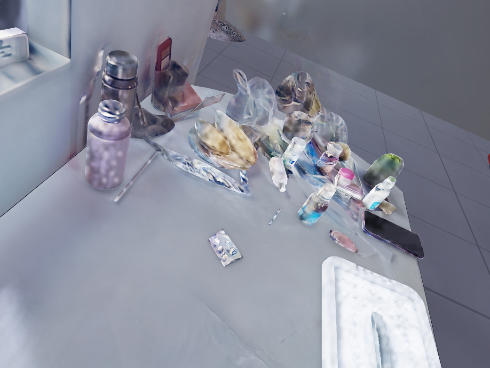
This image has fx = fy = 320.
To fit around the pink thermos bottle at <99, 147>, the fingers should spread 74 millimetres.
